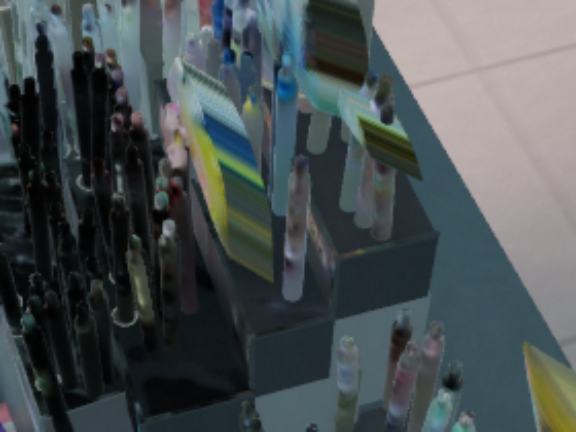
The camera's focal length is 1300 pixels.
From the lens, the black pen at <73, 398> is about 69.6 centimetres away.
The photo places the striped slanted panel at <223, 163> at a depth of 59.8 centimetres.
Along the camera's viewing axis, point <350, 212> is 62.8 centimetres out.
